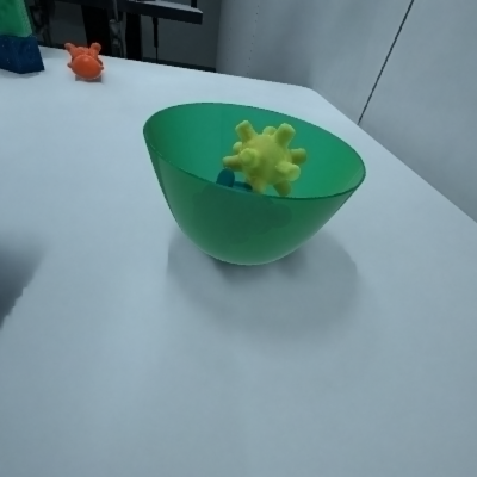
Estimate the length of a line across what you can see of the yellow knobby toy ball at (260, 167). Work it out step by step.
True size: about 5.1 cm
Edges: (252, 190), (276, 130)
Apparent size = sqrt((276 - 252)^2 + (190 - 130)^2) = 65 px
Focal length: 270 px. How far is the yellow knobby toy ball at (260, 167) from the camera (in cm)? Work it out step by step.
Depth = focal length * true size / apparent size = 270 * 5.1 / 65 = 21.2 cm
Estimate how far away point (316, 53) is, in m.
0.778
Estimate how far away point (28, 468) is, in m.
0.108
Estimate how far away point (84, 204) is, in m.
0.237
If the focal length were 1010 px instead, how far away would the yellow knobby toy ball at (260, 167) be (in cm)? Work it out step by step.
Depth = focal length * true size / apparent size = 1010 * 5.1 / 65 = 79.2 cm
